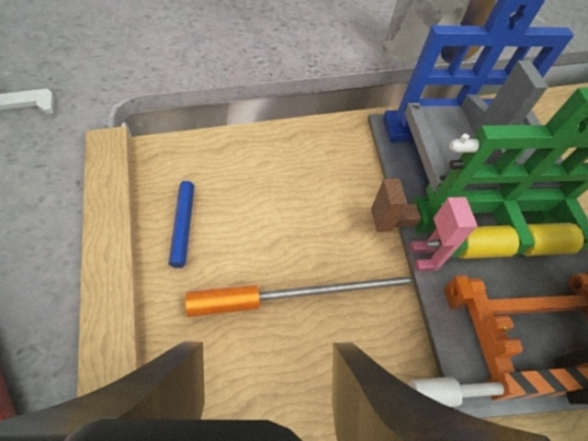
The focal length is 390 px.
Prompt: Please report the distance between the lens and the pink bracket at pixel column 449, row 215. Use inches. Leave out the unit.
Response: 9.9

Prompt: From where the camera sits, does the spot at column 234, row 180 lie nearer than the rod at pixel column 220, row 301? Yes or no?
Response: No

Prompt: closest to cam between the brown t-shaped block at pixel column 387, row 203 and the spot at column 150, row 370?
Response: spot at column 150, row 370

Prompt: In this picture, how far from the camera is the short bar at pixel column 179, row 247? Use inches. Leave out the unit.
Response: 11.1

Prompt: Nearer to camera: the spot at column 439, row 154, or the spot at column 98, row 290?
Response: spot at column 98, row 290

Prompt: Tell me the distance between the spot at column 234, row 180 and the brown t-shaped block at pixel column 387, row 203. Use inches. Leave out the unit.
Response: 5.1

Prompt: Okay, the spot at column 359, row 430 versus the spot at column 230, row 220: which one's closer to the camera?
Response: spot at column 359, row 430

